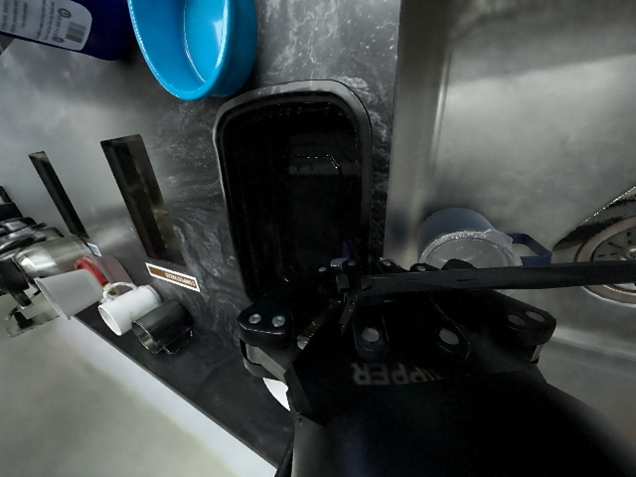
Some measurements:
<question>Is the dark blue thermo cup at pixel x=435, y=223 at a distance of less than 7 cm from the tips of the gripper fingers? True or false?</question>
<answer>False.</answer>
